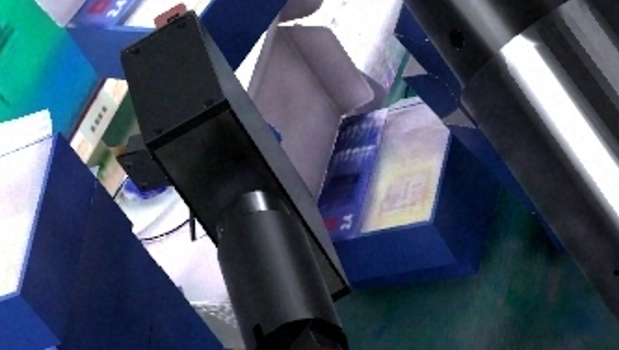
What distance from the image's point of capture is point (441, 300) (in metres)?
1.240

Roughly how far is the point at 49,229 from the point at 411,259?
0.339 meters

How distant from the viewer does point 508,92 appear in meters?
0.528

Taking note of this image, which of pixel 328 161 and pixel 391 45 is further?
pixel 391 45

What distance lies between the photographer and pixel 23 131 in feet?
3.304

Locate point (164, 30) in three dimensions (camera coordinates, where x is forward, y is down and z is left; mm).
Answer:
(844, -72, 72)

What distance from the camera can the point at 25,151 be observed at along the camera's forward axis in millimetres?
999

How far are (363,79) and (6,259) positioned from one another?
1.374 ft

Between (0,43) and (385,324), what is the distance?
0.372 metres

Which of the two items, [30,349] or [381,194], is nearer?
[30,349]

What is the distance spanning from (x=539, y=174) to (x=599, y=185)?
2.1cm

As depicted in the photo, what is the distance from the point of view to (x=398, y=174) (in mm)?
1232

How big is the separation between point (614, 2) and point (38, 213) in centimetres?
48.9

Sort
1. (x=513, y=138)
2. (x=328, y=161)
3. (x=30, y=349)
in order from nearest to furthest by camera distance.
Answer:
(x=513, y=138) → (x=30, y=349) → (x=328, y=161)

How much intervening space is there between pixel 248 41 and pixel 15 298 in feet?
0.642

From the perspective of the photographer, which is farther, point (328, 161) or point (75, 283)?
point (328, 161)

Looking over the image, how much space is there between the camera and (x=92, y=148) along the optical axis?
1376 mm

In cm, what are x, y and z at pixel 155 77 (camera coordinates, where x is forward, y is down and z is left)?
(81.7, -4.7, 7.4)

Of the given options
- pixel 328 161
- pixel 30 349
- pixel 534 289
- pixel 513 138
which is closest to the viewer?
pixel 513 138

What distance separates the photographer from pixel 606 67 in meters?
0.517

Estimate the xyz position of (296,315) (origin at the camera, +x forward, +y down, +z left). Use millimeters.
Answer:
(730, 60, 6)

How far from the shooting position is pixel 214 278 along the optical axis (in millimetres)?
1289

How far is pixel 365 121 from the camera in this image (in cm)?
129.4
